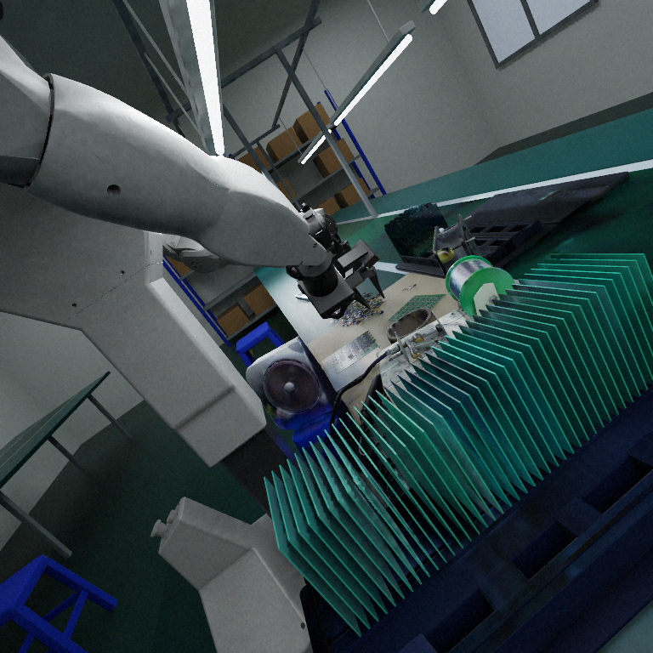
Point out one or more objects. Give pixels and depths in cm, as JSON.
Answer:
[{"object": "boards", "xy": [602, 339], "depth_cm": 34.5}]

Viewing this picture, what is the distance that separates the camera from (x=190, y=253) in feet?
3.625

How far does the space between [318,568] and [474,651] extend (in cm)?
12.0

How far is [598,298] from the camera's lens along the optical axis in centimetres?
33.2

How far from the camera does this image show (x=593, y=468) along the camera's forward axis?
33.6 centimetres

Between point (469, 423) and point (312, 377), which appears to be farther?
point (312, 377)

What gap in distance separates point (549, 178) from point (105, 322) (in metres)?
1.224

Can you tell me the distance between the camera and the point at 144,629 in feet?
5.581

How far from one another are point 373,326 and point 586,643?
75.1 cm

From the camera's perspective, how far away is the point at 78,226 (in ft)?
2.348

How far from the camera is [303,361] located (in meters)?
1.426

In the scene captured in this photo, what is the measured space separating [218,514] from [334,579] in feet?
2.554

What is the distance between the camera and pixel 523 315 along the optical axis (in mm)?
372

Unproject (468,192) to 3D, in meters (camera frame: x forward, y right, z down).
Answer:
(1.603, 0.570, -0.540)

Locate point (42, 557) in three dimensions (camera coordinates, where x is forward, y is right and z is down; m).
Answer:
(1.811, -1.294, 1.051)

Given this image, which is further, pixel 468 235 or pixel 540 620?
pixel 468 235

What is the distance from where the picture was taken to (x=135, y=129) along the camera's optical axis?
0.331 meters

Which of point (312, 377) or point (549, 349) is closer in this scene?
point (549, 349)
